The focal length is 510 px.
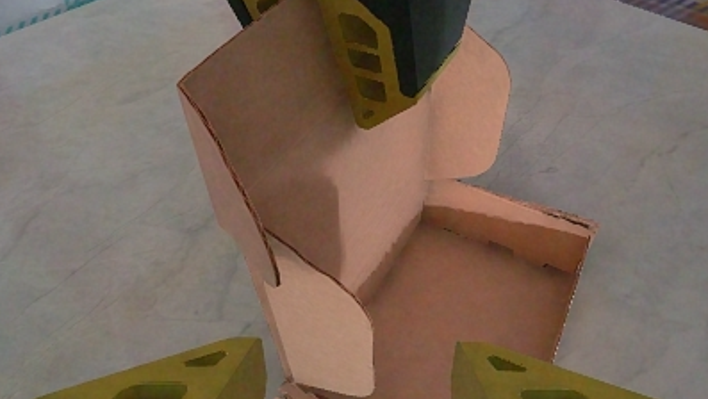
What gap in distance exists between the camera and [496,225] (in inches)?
11.21

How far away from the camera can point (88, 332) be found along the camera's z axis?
0.913 ft

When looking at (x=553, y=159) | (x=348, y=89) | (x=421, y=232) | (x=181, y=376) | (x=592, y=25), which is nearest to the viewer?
(x=181, y=376)

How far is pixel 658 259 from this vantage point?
290 mm

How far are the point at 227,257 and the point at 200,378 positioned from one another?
9.42 inches

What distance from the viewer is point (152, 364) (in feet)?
0.27

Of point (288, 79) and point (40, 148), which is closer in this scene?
point (288, 79)

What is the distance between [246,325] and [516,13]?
1.302 feet

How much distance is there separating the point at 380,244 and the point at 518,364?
0.570ft

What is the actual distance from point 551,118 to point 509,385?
350mm

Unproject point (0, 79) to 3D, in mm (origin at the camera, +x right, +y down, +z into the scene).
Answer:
(-298, -100, 458)

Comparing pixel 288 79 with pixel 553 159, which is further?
pixel 553 159

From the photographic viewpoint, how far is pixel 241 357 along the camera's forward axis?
0.274ft

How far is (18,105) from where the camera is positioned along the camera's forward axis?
430mm

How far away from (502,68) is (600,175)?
0.17m

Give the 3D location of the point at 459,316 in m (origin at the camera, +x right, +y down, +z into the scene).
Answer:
(0.057, 0.063, 0.267)

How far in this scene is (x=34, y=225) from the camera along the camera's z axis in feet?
1.10

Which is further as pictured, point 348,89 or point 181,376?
point 348,89

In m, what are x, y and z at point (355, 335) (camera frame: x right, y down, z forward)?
(0.001, 0.041, 0.147)

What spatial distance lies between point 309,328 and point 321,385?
0.140 ft

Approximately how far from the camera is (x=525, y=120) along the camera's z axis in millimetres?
386

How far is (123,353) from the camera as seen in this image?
26.8 centimetres

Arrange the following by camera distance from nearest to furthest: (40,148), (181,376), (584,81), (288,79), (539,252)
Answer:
(181,376), (288,79), (539,252), (40,148), (584,81)
